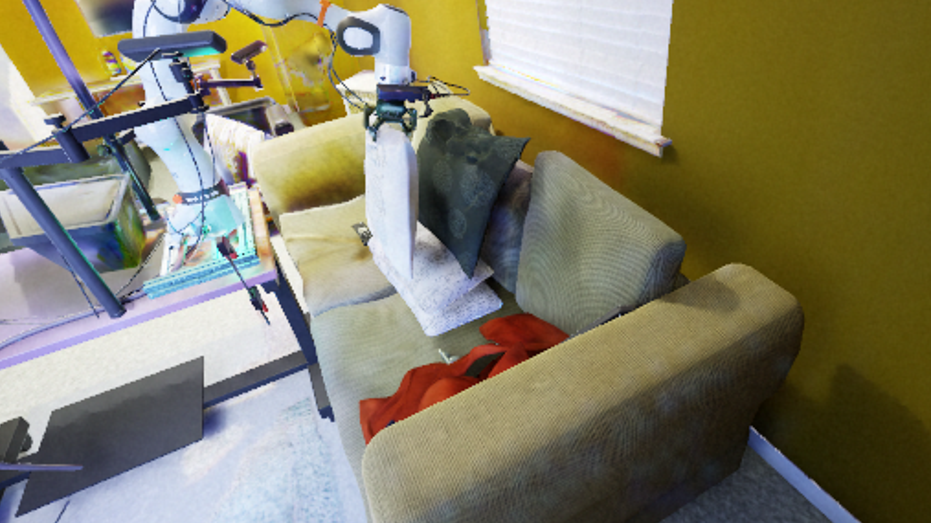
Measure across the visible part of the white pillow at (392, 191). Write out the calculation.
Actual size ≈ 39.2 cm
Opposite edges: (392, 126), (392, 264)
Apparent size = 264 − 126 = 138 px
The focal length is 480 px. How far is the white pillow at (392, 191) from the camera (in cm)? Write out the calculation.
Distance from the camera = focal length × actual size / apparent size = 480 × 39.2 / 138 = 136.3 cm
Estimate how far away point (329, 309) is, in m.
1.647
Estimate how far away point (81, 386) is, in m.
2.014
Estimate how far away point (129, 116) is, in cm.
81.5
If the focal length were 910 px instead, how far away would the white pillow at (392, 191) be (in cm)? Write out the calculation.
Distance from the camera = focal length × actual size / apparent size = 910 × 39.2 / 138 = 258.5 cm
